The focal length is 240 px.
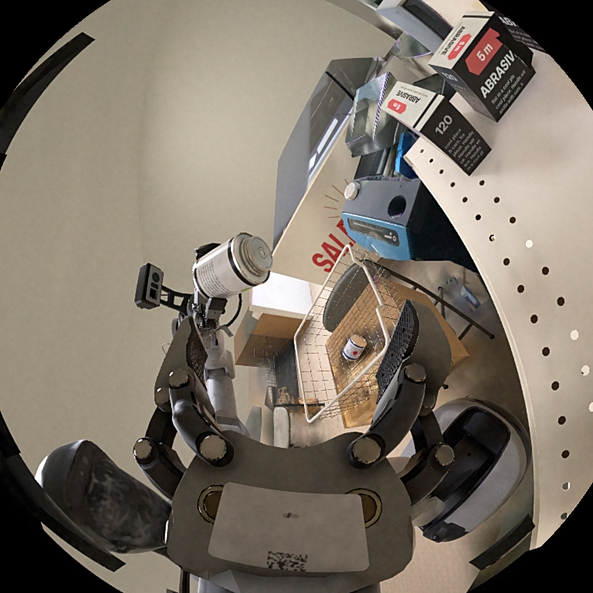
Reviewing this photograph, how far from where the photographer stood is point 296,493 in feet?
0.17

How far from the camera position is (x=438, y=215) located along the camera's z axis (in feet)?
2.33

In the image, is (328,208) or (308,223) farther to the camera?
(308,223)

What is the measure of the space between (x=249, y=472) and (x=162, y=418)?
1.79 inches

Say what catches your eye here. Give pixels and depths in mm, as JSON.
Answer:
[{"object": "cardboard box", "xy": [359, 364], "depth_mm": 895}, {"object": "white wire basket", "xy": [316, 416], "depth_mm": 797}, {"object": "black white abrasive box", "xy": [472, 87], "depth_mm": 111}]

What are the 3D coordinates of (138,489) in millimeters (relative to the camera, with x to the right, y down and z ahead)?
(-247, 302, 233)

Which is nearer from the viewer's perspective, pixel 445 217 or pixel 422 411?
pixel 422 411

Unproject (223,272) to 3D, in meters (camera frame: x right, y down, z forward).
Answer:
(-0.083, -0.027, 0.265)

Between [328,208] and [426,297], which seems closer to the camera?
[426,297]

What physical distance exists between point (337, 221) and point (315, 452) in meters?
1.73

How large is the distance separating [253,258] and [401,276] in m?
0.94

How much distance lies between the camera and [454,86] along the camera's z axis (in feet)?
0.44

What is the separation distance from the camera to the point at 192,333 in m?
0.11

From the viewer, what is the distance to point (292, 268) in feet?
6.76

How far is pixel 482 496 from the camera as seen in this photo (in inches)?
19.94

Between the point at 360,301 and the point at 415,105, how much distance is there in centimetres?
85.2

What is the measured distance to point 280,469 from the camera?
0.186ft

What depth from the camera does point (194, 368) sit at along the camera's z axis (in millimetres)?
93
